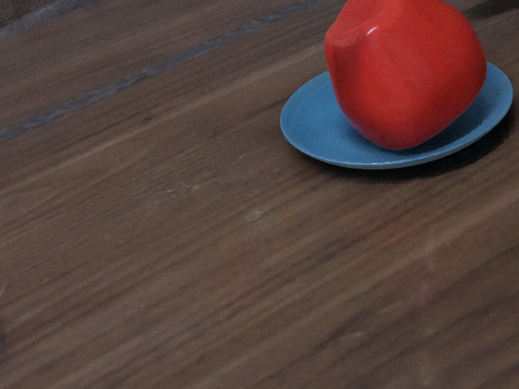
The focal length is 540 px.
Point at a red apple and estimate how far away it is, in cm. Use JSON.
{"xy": [371, 46], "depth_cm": 19.0}
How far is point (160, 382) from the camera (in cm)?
16.1
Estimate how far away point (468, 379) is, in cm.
13.8
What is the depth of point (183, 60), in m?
0.37
